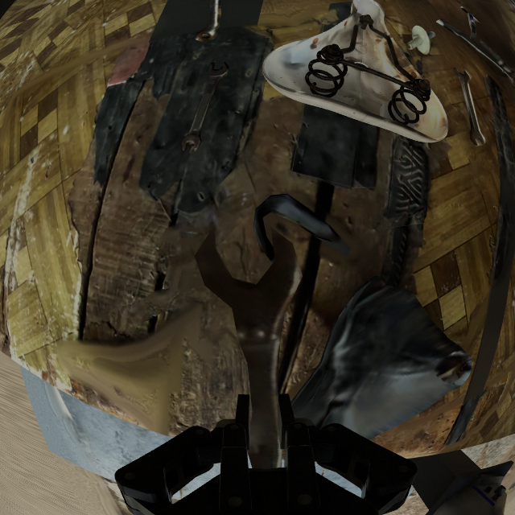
Tell me the sideways offset of the black tyre tread strip at pixel x=403, y=184 relative to the end effector. Answer: 16.4 centimeters to the right
Measure the sideways offset of the dark grey seat cover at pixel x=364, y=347 from the jaws. Answer: 11.3 centimeters to the right
how far is the white bicycle seat at pixel x=396, y=109 off the gripper centerline, left or right? Answer: 14.4 centimeters to the right
how much up/down does the arm need to go, in the end effector's frame, to face the black tyre tread strip at pixel x=403, y=184 straight on Answer: 19.3 centimeters up
